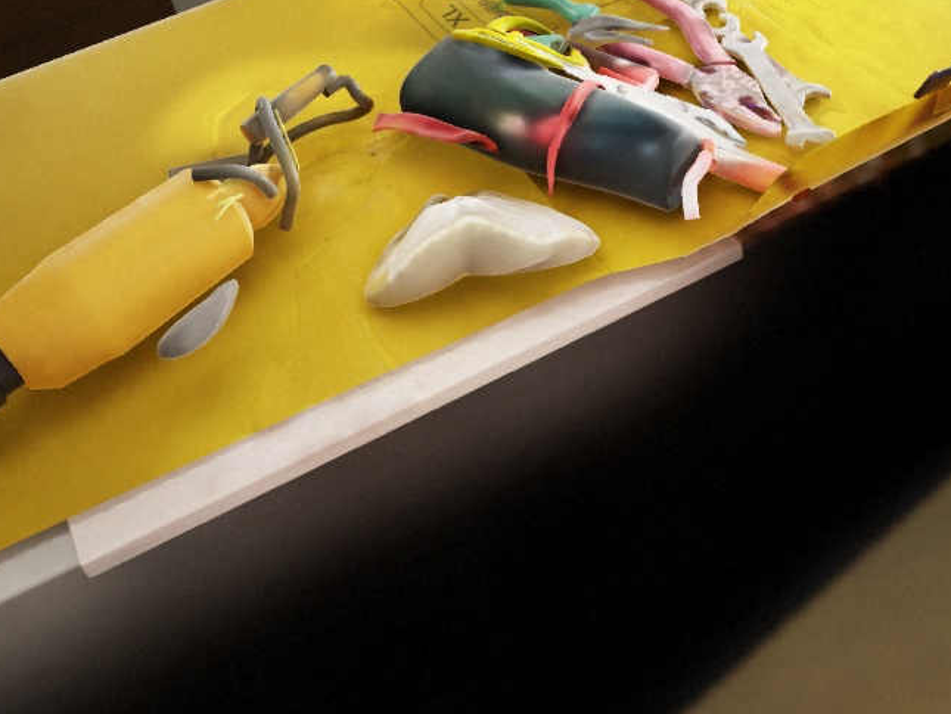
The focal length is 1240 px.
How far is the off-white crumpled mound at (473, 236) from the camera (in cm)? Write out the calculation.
Physical size ≈ 5.0 cm
Edge pixels: (464, 195), (483, 275)
Size in the image = √((483 − 464)² + (275 − 195)²) = 82 px
Depth = focal length × physical size / size in the image = 1240 × 5.0 / 82 = 75.6 cm
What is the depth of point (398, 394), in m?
0.71
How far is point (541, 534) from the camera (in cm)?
85.0
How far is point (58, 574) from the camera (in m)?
0.66
